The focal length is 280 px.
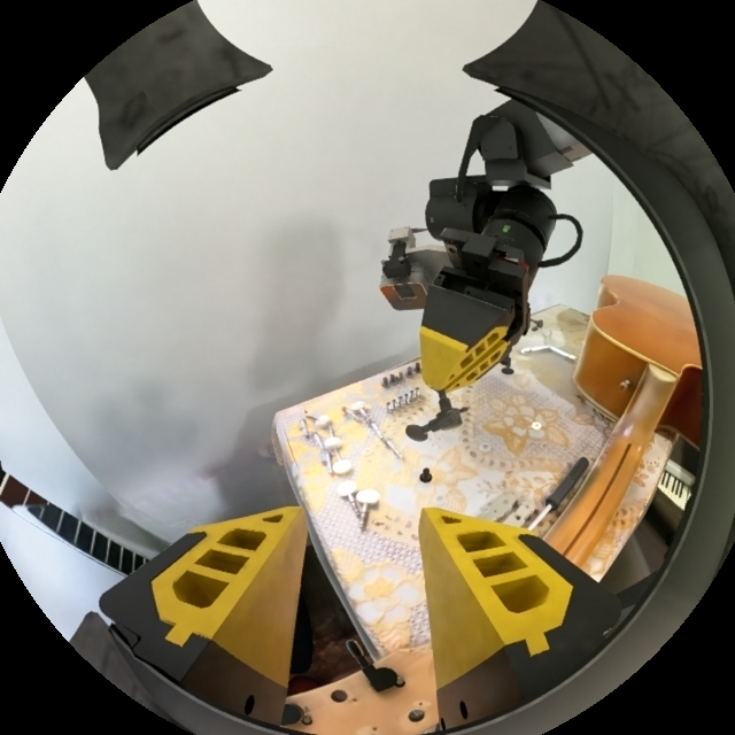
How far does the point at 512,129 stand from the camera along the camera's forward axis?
5.20 inches

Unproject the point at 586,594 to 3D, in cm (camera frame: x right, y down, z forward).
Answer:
(4.1, 4.2, 2.8)

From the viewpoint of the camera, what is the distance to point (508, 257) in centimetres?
14.9

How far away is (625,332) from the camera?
0.257 metres

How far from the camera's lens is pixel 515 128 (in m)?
0.132

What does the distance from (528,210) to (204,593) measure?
282 millimetres

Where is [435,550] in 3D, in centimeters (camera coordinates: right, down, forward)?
(1.9, 5.1, 6.5)

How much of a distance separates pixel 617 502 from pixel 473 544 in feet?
0.819

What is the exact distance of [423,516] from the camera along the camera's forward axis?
0.269ft

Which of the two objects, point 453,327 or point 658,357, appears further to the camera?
point 658,357

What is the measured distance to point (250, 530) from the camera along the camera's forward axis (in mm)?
64

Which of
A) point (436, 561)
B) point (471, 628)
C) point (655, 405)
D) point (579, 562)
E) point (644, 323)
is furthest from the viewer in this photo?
point (644, 323)

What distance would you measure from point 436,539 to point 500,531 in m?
0.018

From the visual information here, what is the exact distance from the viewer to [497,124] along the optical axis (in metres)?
0.138

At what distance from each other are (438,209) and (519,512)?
303 millimetres

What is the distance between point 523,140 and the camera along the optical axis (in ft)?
0.454

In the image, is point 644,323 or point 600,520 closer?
point 600,520
